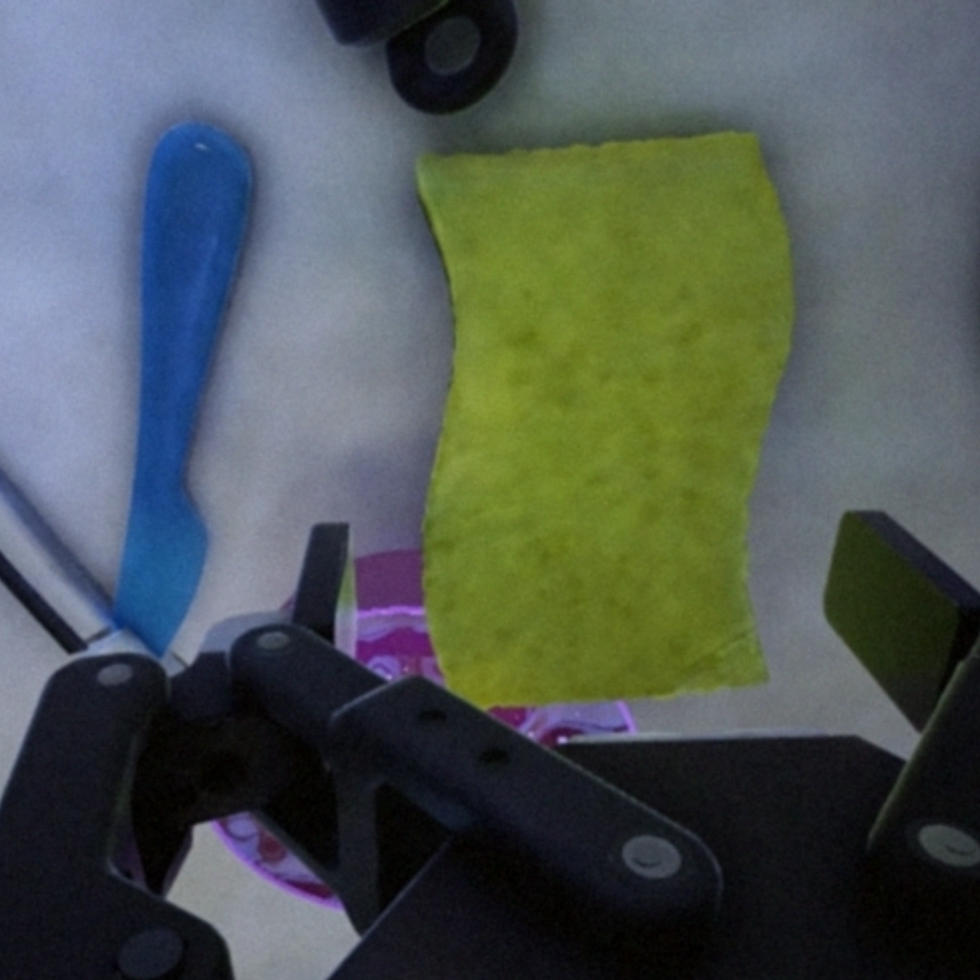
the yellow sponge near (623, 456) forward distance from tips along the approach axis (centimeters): 2.2
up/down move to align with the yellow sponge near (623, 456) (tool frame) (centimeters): up by 0.8
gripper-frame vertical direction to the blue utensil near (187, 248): up
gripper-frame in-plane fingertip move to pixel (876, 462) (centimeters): right by 9.5, down by 1.4
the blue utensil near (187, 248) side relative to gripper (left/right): left
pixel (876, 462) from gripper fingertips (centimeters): 12.0
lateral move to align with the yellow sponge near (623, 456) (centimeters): right by 1.2
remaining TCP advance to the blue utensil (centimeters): 6.2
